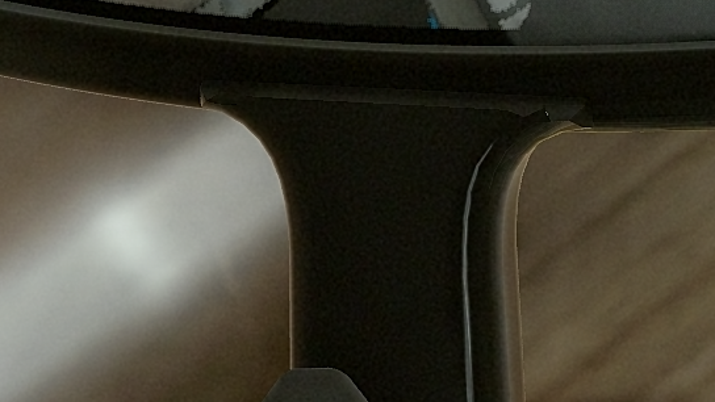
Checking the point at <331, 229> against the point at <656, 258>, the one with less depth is the point at <331, 229>.
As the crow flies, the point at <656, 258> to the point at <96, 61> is 8.0 cm.
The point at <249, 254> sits 18.4 cm from the camera.
